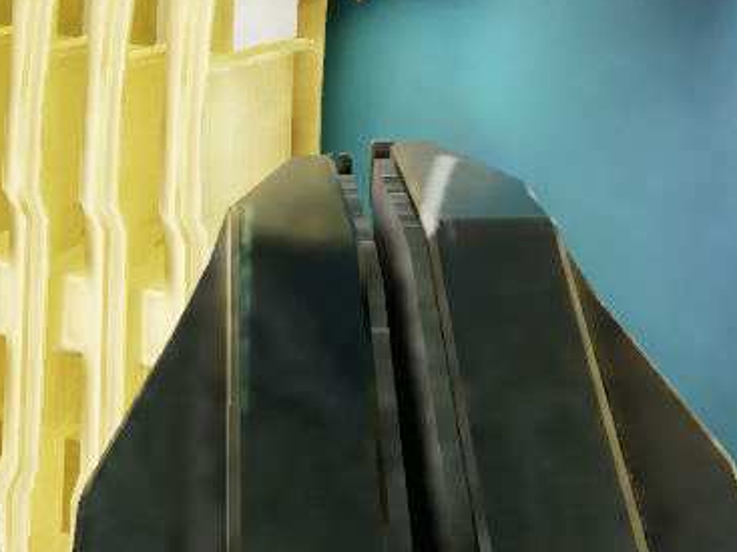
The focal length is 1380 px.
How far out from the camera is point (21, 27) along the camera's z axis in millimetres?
122

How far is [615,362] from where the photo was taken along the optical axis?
78 mm

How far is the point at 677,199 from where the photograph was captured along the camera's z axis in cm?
13.9

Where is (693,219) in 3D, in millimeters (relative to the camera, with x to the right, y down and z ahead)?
(32, -6, 139)

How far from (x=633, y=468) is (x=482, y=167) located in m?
0.029

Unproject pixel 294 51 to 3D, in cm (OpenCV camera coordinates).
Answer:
(-0.8, -2.3, 13.9)

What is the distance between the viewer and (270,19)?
0.131m

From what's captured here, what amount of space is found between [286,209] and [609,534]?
0.035 meters

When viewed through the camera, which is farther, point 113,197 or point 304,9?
point 304,9

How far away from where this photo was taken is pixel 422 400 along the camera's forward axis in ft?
0.236

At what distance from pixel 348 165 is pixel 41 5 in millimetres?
36

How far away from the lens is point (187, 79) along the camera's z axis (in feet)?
0.388

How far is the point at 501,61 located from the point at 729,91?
0.89 inches

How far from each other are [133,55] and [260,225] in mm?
49

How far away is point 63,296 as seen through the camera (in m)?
0.133

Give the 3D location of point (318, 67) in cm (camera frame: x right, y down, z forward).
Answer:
(-0.5, -2.2, 14.5)

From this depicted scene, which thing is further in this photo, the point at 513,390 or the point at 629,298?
the point at 629,298

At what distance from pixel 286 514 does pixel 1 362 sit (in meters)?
0.094

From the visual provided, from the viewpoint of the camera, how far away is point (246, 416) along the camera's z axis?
6.6cm

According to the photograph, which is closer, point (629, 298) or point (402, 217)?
point (402, 217)

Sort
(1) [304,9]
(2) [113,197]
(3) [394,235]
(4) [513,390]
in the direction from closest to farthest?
(4) [513,390] → (3) [394,235] → (2) [113,197] → (1) [304,9]

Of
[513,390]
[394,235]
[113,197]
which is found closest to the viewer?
[513,390]

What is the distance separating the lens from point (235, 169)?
0.135 metres
